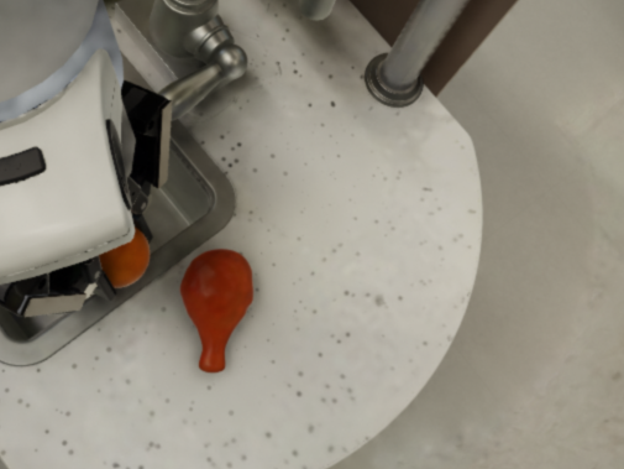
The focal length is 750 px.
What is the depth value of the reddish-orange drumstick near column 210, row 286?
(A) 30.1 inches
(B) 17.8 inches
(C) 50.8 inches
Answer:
(B)
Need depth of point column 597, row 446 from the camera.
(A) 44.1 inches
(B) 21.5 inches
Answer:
(A)
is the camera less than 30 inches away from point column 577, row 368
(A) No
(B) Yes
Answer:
(A)
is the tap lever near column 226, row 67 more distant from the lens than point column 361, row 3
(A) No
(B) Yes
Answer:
(A)
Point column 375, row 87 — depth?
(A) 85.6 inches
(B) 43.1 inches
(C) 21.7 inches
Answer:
(C)
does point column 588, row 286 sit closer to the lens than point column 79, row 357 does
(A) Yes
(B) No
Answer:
(B)
